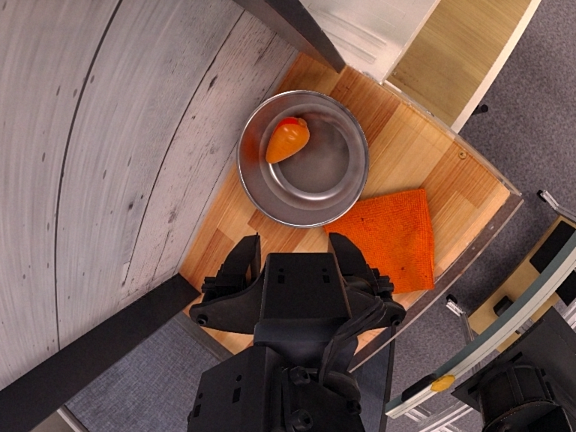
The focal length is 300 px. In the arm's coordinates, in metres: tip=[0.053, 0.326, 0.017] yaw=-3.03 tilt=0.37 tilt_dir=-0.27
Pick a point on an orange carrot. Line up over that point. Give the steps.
Orange carrot: at (286, 133)
Spot straight below the gripper: (324, 215)
Gap right in the picture ≈ -0.036 m
Gap up in the picture ≈ 0.073 m
Picture right, in the arm's axes = (cos(yaw), sin(yaw)) = (cos(-3.03), sin(-3.03)) = (-0.994, -0.111)
Picture up, in the arm's axes = (-sin(yaw), cos(yaw)) = (0.111, -0.994)
Move = gap right × picture right + gap up × picture up = -0.036 × (-0.994, -0.111) + 0.073 × (0.111, -0.994) = (0.044, -0.069) m
New position = tip + move = (0.053, 0.326) + (0.044, -0.069) = (0.097, 0.257) m
Length of the move = √(0.044² + (-0.069)²) = 0.082 m
Lined up to begin with (within 0.02 m)? 0.082 ≥ 0.02, so no
